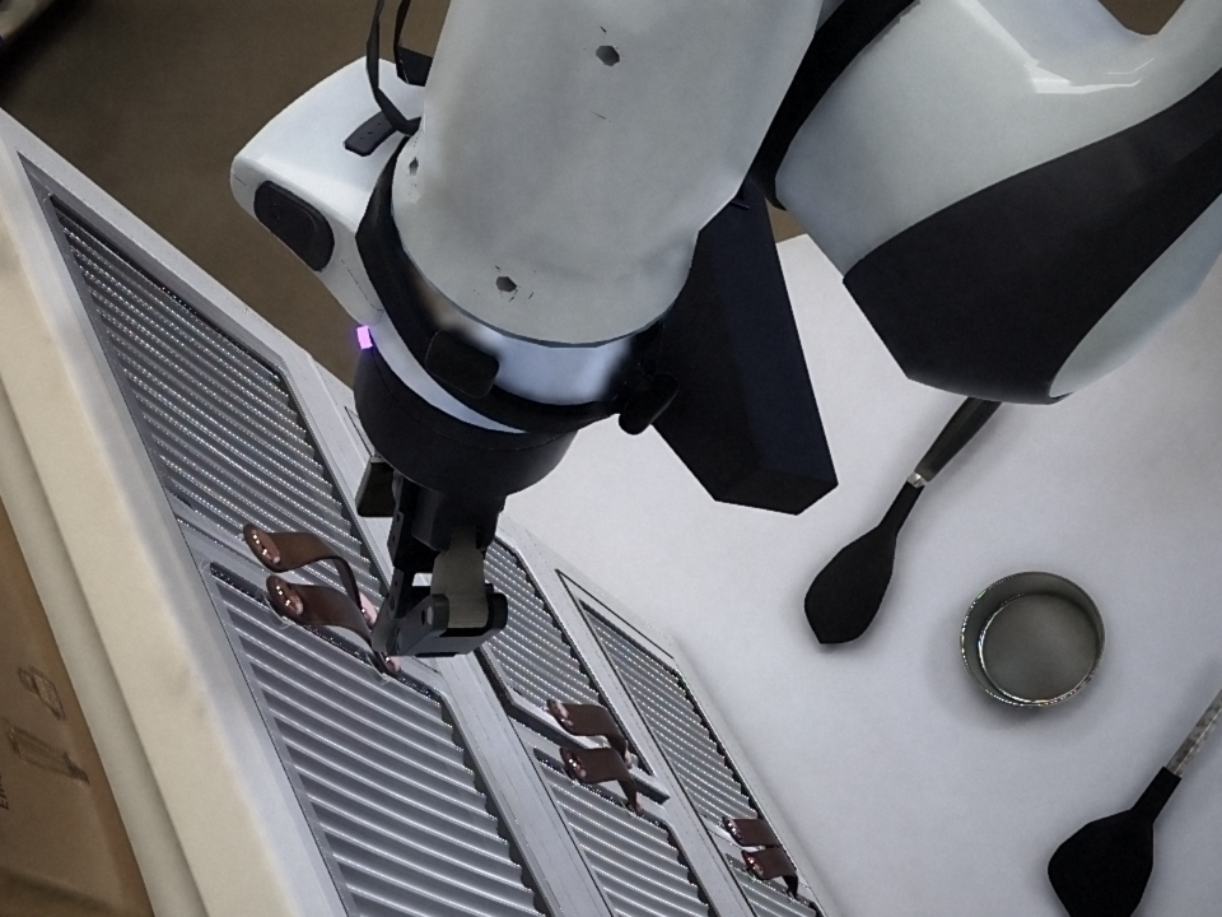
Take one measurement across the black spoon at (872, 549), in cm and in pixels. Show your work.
Actual size ≈ 19.7 cm
Edge pixels: (818, 641), (959, 405)
Apparent size = √((959 - 818)² + (641 - 405)²) = 275 px
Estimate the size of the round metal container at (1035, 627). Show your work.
Actual size ≈ 9.4 cm
Edge pixels: (959, 639), (1104, 639)
Apparent size = 1104 - 959 = 145 px
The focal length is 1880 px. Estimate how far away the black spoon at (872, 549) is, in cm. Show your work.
Distance = focal length · actual size / apparent size = 1880 · 19.7 / 275 = 134.7 cm
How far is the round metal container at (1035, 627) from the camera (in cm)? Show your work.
Distance = focal length · actual size / apparent size = 1880 · 9.4 / 145 = 121.9 cm
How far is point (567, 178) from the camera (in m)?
0.45
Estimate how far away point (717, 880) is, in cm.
102.9
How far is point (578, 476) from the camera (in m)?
1.50
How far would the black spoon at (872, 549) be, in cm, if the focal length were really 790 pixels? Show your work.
Distance = focal length · actual size / apparent size = 790 · 19.7 / 275 = 56.6 cm
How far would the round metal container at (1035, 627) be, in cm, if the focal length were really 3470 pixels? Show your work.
Distance = focal length · actual size / apparent size = 3470 · 9.4 / 145 = 225.0 cm
